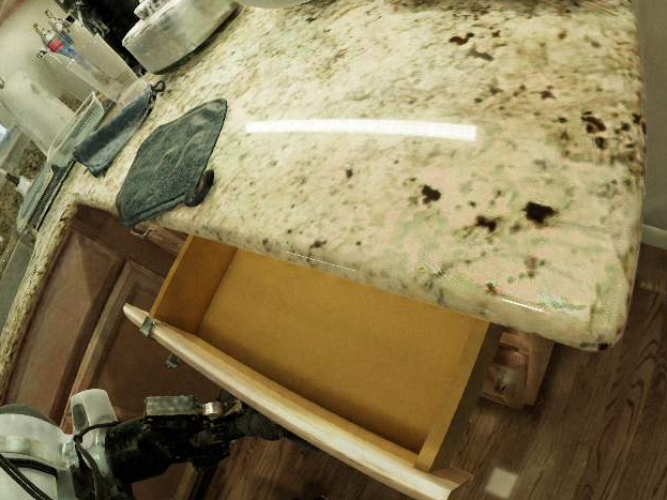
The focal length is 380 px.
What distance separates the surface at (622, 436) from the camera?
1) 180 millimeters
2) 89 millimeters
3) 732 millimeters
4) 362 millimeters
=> 3) 732 millimeters
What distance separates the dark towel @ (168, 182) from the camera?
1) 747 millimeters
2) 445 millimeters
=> 2) 445 millimeters
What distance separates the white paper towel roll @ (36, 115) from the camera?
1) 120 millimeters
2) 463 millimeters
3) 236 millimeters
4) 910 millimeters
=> 4) 910 millimeters
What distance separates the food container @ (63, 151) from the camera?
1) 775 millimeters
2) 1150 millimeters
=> 1) 775 millimeters
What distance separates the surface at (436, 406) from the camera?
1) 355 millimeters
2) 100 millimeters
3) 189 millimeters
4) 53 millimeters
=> 1) 355 millimeters
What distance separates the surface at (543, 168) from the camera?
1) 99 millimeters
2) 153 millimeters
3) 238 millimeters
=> 3) 238 millimeters
